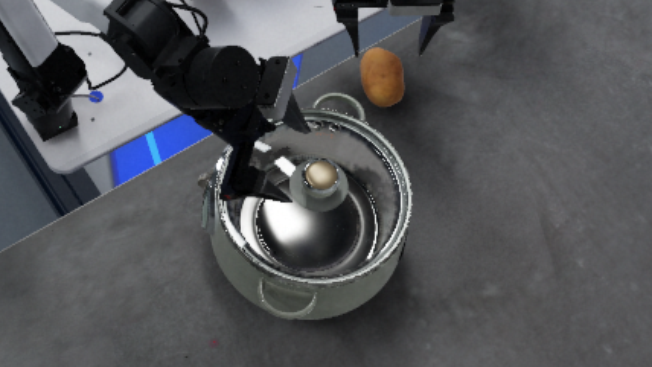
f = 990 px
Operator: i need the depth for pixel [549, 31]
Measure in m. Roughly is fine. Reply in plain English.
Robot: Depth: 1.5 m.
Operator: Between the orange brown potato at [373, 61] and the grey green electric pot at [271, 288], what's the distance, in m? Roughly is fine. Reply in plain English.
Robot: approx 0.4 m
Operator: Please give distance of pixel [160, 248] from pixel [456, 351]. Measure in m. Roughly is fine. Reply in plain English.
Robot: That's roughly 0.4 m.
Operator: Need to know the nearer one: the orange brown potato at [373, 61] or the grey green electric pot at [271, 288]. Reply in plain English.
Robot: Going with the grey green electric pot.
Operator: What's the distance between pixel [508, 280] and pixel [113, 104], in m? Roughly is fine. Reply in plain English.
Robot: Just about 0.6 m.
